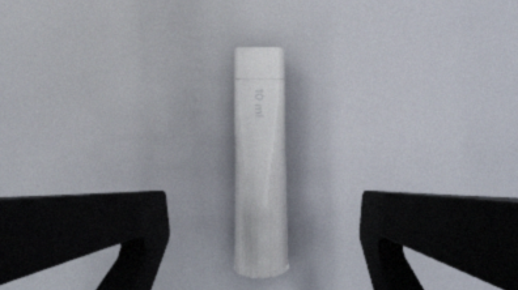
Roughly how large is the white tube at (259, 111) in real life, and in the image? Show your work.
Actual size ≈ 6.1 cm
Endpoints: (259, 47), (260, 207)
Size in pixels = sqrt((260 - 259)^2 + (207 - 47)^2) = 160 px
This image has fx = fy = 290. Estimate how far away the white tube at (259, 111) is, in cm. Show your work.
Depth = focal length * actual size / size in pixels = 290 * 6.1 / 160 = 11.1 cm
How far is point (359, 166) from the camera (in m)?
0.131
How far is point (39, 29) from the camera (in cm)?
13.1
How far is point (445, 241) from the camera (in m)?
0.042
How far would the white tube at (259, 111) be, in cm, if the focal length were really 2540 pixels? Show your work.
Depth = focal length * actual size / size in pixels = 2540 * 6.1 / 160 = 96.8 cm
